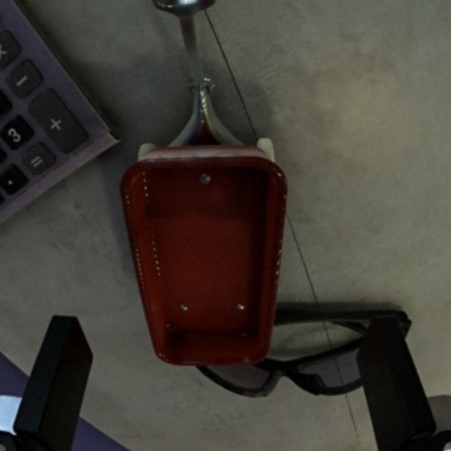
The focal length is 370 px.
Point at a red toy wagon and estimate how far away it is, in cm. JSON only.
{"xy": [197, 291], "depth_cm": 15.3}
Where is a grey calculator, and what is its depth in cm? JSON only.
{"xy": [28, 127], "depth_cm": 12.7}
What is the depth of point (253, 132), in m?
0.14
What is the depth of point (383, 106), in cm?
13.8
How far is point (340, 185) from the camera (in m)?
0.16
